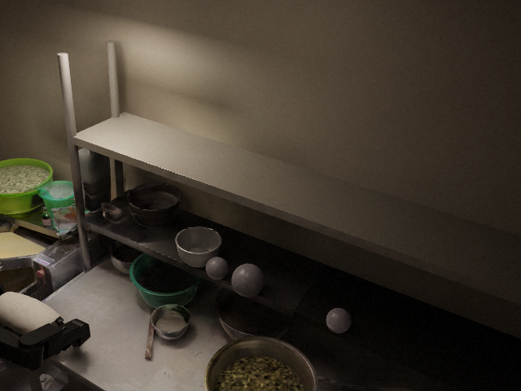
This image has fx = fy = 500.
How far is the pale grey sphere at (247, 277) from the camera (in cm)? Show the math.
True size ≈ 13.4 cm
Edges: (247, 263), (247, 296)
Size in the image = 296 - 263 = 33 px
Distance = focal length × true size / size in the image = 500 × 13.4 / 33 = 203.0 cm
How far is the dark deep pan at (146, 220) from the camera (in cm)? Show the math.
True size ≈ 24.5 cm
Edges: (129, 204), (179, 204)
Size in the image = 179 - 129 = 50 px
Distance = focal length × true size / size in the image = 500 × 24.5 / 50 = 245.0 cm
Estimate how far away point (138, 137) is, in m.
2.33
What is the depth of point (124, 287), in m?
2.58
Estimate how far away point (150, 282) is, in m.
2.52
